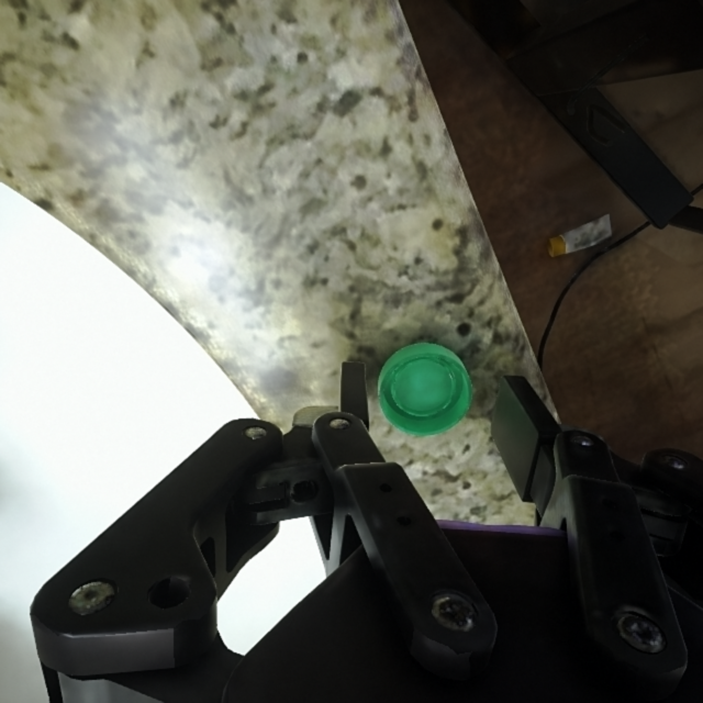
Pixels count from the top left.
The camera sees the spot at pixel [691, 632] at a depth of eight centimetres.
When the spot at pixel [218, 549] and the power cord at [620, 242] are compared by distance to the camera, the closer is the spot at pixel [218, 549].
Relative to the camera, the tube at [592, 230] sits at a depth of ninety-six centimetres.
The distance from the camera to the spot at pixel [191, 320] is seventeen centimetres.
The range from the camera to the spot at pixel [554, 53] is sixty-four centimetres.
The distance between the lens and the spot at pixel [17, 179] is sixteen centimetres.
